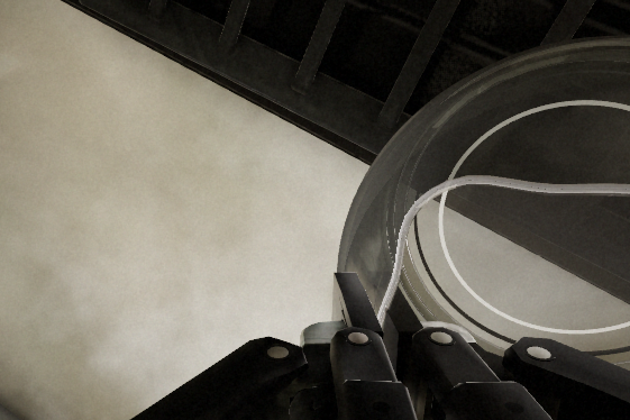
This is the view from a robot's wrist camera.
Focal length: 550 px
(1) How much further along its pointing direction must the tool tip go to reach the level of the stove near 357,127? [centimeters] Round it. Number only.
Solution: 15
